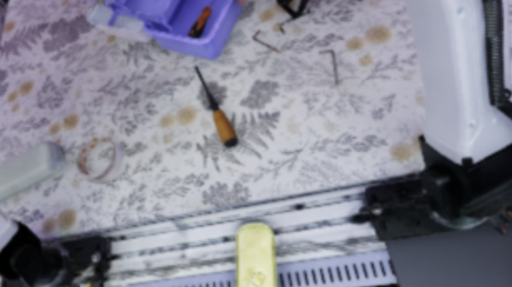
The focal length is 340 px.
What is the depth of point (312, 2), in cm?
64.5
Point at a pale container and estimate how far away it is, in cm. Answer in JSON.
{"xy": [47, 159], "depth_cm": 64.6}
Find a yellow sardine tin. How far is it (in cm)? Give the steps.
Location: (247, 241)
Edges: (235, 266), (276, 264)
Size in the image = √((276 − 235)² + (266 − 264)²) = 41 px
Actual size ≈ 5.7 cm
Depth = focal length × actual size / size in the image = 340 × 5.7 / 41 = 47.3 cm
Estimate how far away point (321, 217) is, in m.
0.49
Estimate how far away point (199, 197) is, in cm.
56.5
